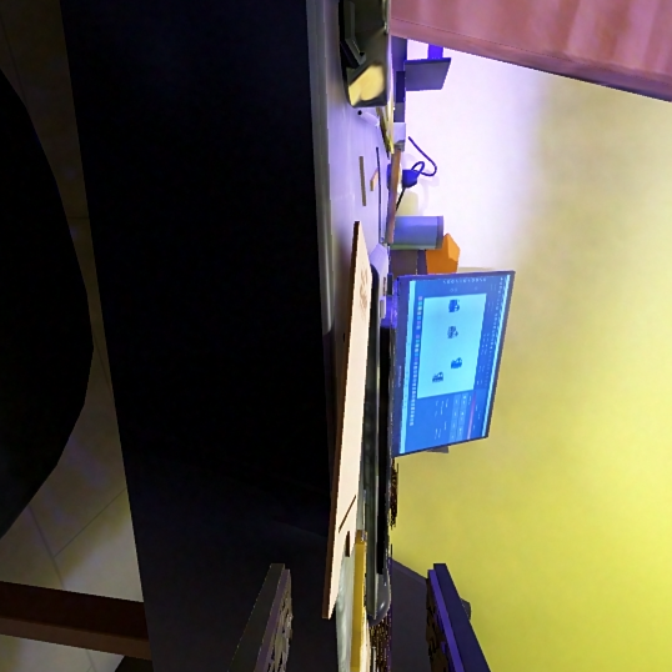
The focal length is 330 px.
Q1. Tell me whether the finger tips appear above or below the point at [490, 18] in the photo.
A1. In the photo, the finger tips are below the point at [490, 18].

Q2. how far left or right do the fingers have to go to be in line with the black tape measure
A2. It comes to 0.001m to the right.

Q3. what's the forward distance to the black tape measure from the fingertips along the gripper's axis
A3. Roughly 0.066m.

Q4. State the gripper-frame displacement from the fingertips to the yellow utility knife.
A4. Move the gripper 0.001m to the right, 0.195m down and 0.178m forward.

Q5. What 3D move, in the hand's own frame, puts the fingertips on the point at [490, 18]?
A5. 0.074m to the right, 0.257m up and 0.095m forward in the hand's frame.

